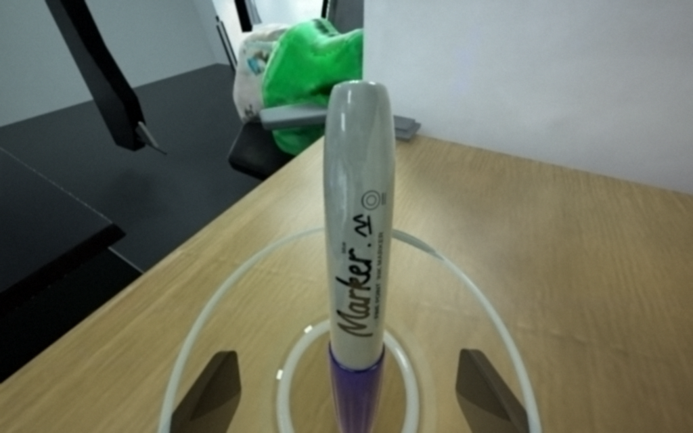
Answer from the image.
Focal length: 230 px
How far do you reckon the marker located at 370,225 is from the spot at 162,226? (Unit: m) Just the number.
1.566
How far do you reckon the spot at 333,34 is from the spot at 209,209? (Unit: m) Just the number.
1.141
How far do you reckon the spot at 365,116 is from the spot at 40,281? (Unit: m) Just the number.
0.353
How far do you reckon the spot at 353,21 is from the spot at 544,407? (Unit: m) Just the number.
1.048
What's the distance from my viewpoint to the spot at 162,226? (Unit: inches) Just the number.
48.9
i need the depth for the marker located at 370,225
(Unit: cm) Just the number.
5.8
